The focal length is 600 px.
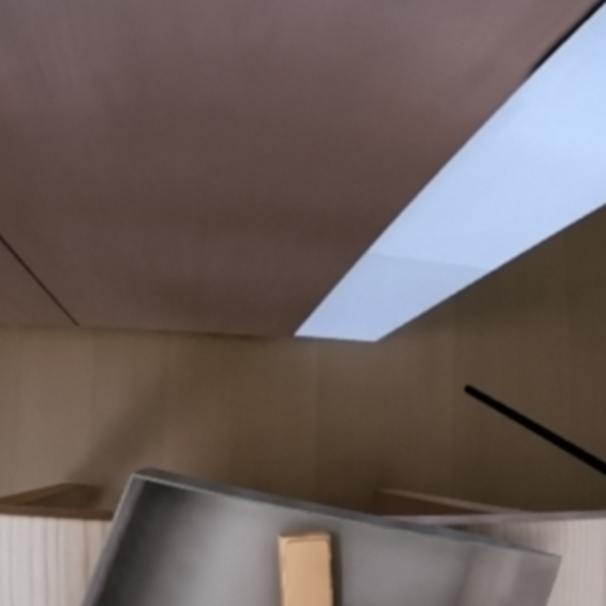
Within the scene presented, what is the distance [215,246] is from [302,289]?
146 mm

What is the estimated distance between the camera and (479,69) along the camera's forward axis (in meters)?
0.25

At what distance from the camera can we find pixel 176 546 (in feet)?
0.60

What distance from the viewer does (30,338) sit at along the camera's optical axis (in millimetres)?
897

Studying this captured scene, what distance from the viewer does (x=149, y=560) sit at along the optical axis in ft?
0.59

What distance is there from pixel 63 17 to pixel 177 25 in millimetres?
49

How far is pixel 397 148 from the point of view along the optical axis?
0.33 meters

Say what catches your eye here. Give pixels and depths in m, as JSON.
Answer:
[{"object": "beige toy brick", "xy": [300, 583], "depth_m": 0.174}]

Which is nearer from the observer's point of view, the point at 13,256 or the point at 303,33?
the point at 303,33

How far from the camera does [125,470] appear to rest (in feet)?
2.87

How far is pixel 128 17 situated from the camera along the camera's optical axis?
0.750 ft

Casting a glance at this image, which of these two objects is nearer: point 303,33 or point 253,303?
point 303,33

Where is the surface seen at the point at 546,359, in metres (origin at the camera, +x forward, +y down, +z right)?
(1.046, 0.096, 0.450)

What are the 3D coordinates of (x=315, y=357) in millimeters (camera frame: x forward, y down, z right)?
(969, 89, 20)

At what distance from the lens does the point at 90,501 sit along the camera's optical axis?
0.85m

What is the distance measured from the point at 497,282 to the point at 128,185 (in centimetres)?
82.1

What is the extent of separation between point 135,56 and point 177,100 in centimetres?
4.1

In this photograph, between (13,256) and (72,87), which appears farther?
(13,256)
